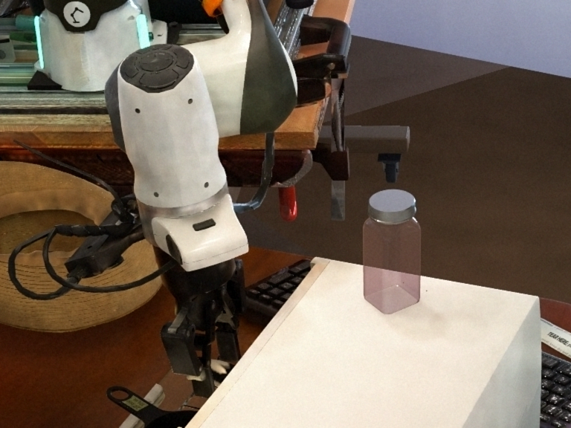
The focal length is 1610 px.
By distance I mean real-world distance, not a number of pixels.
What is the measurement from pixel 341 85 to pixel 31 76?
43.5 cm

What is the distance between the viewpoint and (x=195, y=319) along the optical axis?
155.1cm

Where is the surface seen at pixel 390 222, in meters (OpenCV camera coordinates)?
(0.094, 0.008, 1.435)

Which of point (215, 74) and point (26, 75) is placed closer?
point (215, 74)

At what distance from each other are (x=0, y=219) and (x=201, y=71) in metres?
0.581

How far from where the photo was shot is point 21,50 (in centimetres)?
235.3

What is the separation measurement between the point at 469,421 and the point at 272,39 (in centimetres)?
43.0

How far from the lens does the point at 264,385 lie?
139.7 centimetres

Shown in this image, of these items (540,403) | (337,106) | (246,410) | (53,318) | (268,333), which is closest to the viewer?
(246,410)

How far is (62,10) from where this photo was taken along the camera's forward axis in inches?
83.02

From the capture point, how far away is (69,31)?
212.3cm

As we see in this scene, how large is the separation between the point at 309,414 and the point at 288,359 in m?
0.083

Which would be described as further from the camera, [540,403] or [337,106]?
[337,106]

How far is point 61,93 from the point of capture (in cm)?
216.9

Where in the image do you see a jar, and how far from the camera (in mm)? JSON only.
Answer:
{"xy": [385, 291], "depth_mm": 1465}

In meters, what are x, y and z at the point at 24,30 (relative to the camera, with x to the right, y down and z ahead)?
(-0.370, -0.261, 2.269)

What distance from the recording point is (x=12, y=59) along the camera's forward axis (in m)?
2.348

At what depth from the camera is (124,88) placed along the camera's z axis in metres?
1.446
